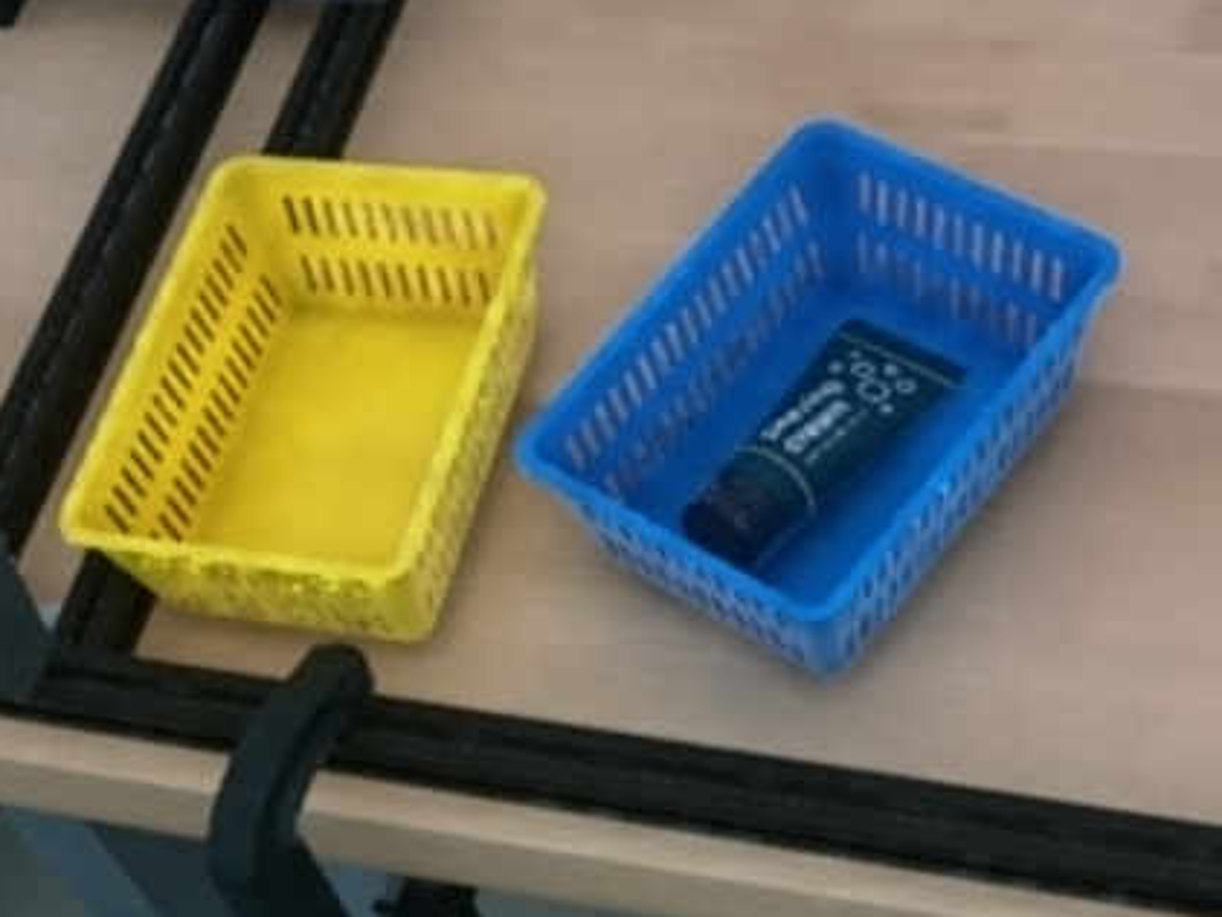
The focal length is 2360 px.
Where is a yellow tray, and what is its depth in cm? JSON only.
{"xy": [410, 399], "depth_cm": 77.7}
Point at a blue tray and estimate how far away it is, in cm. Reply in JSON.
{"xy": [869, 558], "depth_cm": 64.2}
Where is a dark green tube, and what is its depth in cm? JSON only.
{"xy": [860, 378], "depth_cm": 73.2}
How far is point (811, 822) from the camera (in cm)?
64.9
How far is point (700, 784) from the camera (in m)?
0.662
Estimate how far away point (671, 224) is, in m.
0.797
